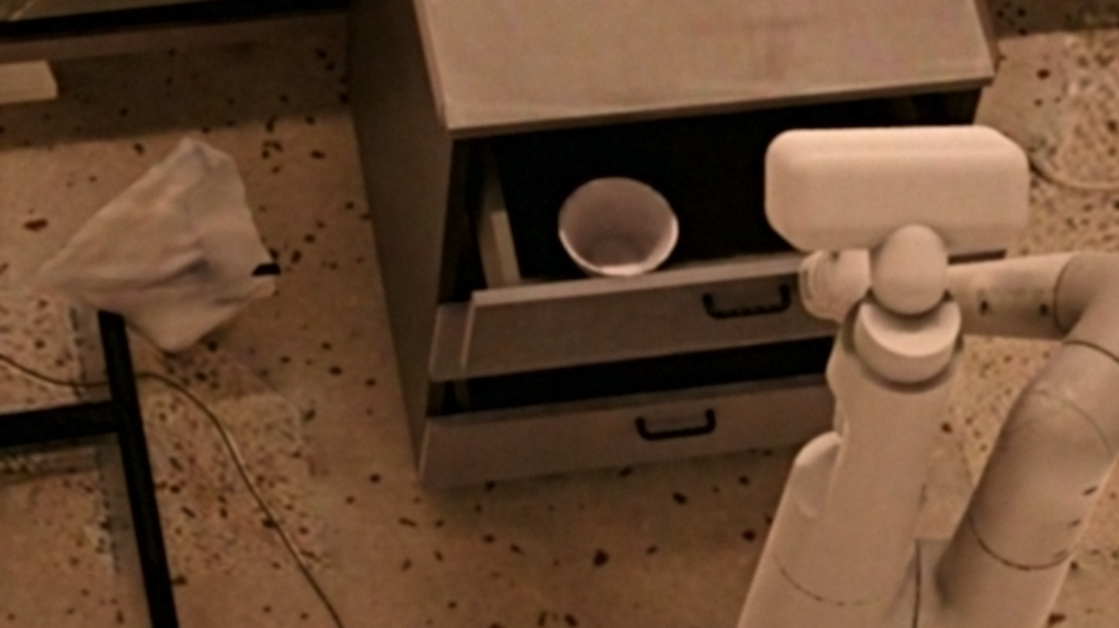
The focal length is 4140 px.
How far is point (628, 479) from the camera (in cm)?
507.1
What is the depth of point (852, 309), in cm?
383.2
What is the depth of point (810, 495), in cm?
400.1
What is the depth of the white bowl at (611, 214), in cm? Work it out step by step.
Real size ≈ 12.9 cm
Opposite edges: (560, 232), (676, 220)
Size in pixels = √((676 - 560)² + (232 - 220)²) = 117 px
Depth = focal length × real size / size in pixels = 4140 × 12.9 / 117 = 456.5 cm
